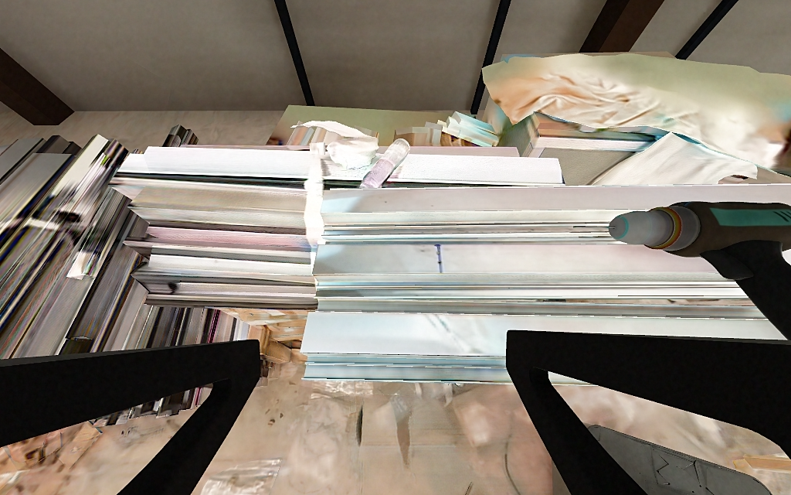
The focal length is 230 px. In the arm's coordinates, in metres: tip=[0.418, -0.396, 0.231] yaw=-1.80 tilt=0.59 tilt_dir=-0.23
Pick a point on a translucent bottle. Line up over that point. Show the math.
Translucent bottle: at (374, 175)
Where the gripper would land: (391, 374)
Error right in the picture ≈ -0.036 m
Error up in the picture ≈ 0.335 m
Picture right, in the arm's axes = (cos(yaw), sin(yaw)) = (cos(-1.80), sin(-1.80)) = (-0.227, -0.974)
Picture up, in the arm's axes = (-sin(yaw), cos(yaw)) = (0.974, -0.227)
Move = error right · picture right + error up · picture up = -0.036 · (-0.227, -0.974) + 0.335 · (0.974, -0.227) = (0.334, -0.041) m
Target = tip + move = (0.418, -0.396) + (0.334, -0.041) = (0.752, -0.437) m
Distance to move = √(0.334² + (-0.041)²) = 0.337 m
Lined up to begin with (within 0.02 m)? 0.337 ≥ 0.02, so no
